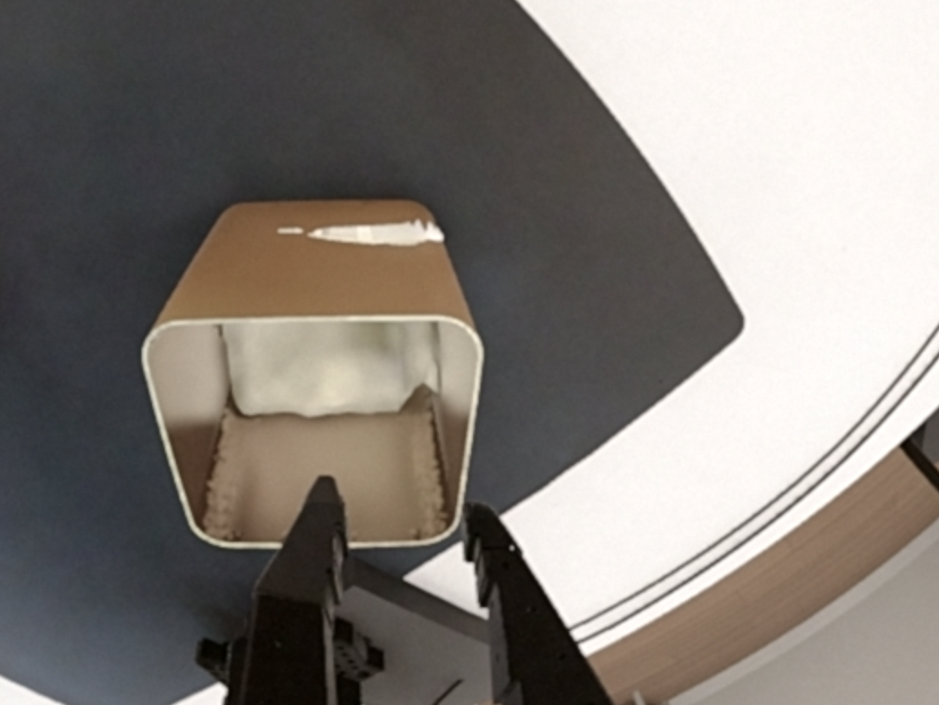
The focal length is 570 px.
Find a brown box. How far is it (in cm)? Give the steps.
Pixel: (231, 272)
Endpoints: (147, 375), (480, 371)
Apparent size = √((480 − 147)² + (375 − 371)²) = 333 px
True size ≈ 7.9 cm
Distance = focal length × true size / apparent size = 570 × 7.9 / 333 = 13.5 cm
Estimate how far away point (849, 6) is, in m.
0.138
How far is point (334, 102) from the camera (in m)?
0.161
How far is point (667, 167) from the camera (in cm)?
18.0
